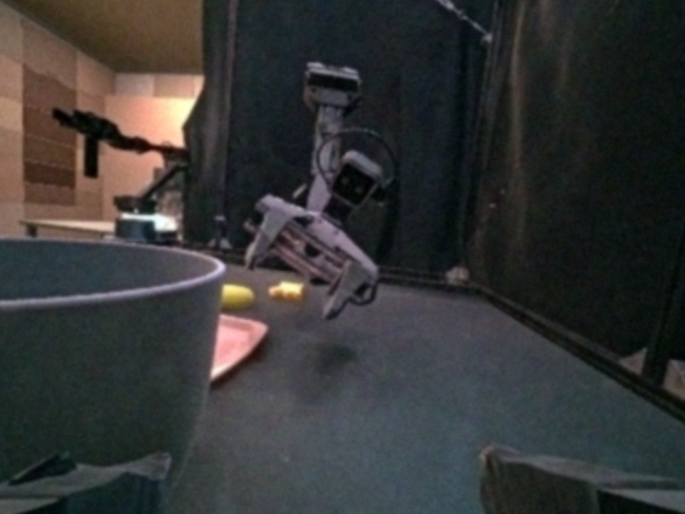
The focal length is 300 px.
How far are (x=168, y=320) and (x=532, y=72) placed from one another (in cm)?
83.4

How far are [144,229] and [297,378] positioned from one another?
0.793 meters

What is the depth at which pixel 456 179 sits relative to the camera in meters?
0.895

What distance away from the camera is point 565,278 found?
49.4 centimetres

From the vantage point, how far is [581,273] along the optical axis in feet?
1.527

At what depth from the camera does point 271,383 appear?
23.5 centimetres

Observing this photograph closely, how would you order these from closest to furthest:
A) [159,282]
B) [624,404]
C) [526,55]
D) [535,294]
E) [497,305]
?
[159,282] → [624,404] → [535,294] → [497,305] → [526,55]

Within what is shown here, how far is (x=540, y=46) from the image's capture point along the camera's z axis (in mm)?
654

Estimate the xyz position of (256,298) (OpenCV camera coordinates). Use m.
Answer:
(-0.145, 0.067, 0.470)

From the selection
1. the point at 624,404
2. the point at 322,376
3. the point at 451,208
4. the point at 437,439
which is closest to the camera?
the point at 437,439

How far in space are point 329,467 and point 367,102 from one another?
992mm

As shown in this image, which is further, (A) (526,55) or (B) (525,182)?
(A) (526,55)

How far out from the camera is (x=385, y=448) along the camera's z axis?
0.607 ft

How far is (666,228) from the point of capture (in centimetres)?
37.0

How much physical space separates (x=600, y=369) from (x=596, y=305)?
10.4cm

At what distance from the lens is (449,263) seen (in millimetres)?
923

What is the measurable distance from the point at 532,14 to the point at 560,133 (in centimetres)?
35.9

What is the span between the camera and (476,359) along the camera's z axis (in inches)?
13.62

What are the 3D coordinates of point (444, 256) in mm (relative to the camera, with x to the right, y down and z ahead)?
(290, -1, 920)

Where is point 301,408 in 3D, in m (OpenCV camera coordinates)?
(-0.032, 0.107, 0.210)

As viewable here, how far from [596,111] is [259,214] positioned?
50.6cm

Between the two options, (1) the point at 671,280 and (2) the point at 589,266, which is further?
(2) the point at 589,266

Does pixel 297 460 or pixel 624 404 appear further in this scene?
pixel 624 404
